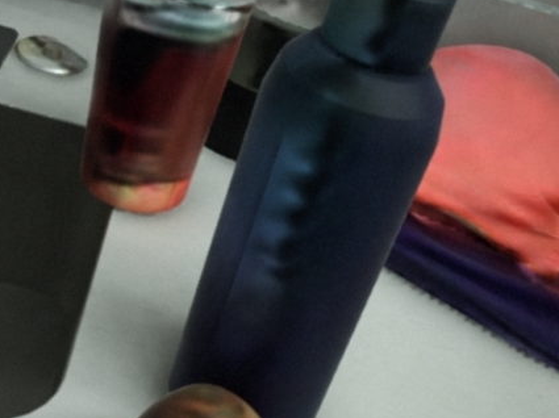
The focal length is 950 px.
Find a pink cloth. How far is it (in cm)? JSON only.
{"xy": [487, 158], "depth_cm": 65.5}
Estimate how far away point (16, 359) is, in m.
0.647
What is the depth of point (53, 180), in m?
0.651
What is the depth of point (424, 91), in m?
0.345
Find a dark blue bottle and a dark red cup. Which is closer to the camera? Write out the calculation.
Dark blue bottle: at (324, 116), depth ≈ 33.7 cm
Dark red cup: at (121, 147), depth ≈ 53.3 cm
Comparison: 33.7 < 53.3
Answer: dark blue bottle
